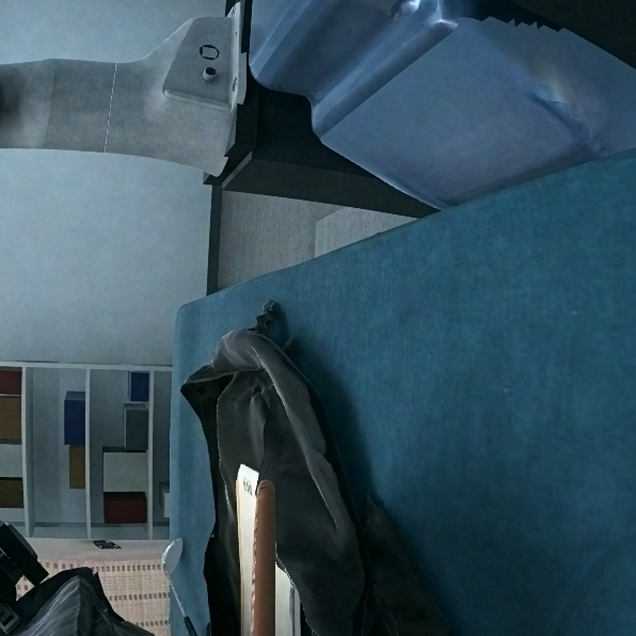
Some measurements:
larger camera distance pixel <393, 609> or pixel <329, 455>: Pixel <329, 455>.
nearer of pixel <343, 512> and pixel <248, 165>: Pixel <343, 512>.
pixel <231, 84> camera range: 0.578 m.
pixel <270, 128> depth: 0.592 m.
pixel <90, 122> camera range: 0.541 m.
